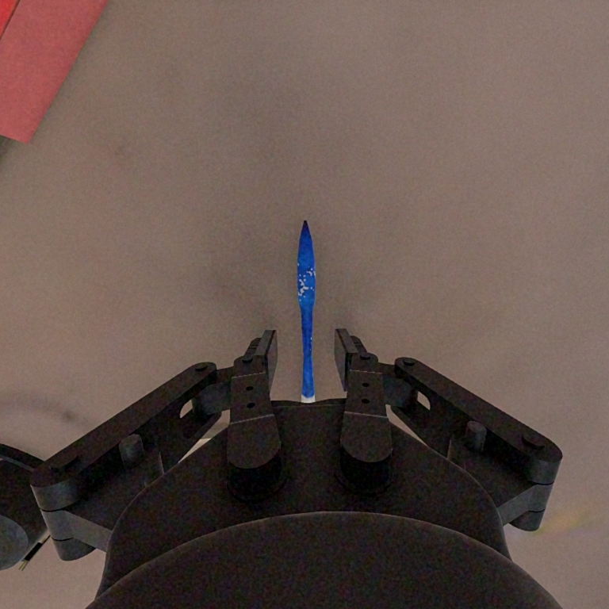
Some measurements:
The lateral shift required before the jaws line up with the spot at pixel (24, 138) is 0.14 meters left.
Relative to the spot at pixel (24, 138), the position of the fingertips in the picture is lower.
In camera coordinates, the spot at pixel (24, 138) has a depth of 0.12 meters.
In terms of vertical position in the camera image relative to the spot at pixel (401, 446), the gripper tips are further up.
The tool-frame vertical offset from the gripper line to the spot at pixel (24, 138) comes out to 0.11 meters up.
